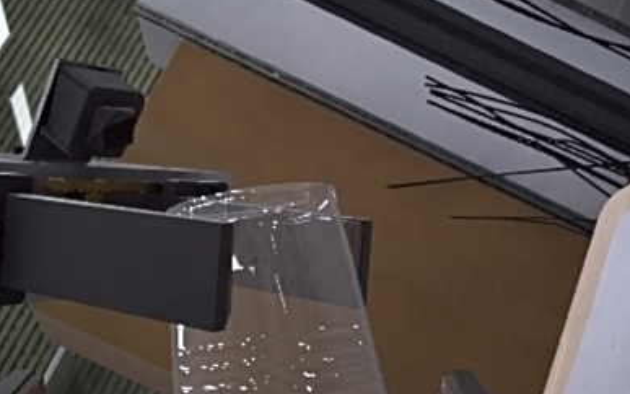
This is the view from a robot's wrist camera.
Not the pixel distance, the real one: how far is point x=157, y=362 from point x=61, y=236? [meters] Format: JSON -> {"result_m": 1.9}
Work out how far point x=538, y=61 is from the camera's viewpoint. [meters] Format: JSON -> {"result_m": 1.6}
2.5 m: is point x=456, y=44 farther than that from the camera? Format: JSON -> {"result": false}
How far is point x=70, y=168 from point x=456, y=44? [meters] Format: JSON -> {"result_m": 1.4}
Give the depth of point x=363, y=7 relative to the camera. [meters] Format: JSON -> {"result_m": 1.6}
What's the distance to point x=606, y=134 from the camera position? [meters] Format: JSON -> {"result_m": 1.6}
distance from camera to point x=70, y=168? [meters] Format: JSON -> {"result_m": 0.3}
